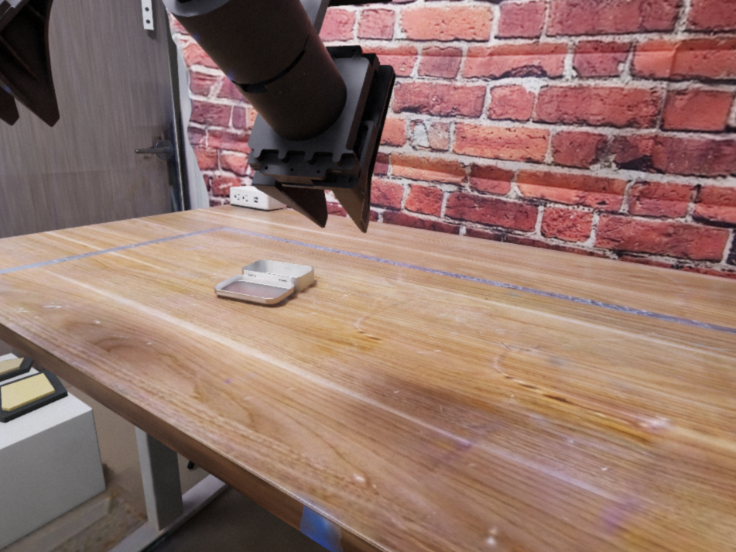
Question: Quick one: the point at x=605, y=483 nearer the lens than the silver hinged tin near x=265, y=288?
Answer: Yes

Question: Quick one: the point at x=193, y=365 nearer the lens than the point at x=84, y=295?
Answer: Yes

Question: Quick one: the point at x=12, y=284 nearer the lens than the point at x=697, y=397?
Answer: No

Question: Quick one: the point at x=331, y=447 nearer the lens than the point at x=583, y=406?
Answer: Yes

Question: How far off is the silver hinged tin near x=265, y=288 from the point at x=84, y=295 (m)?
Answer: 0.224 metres

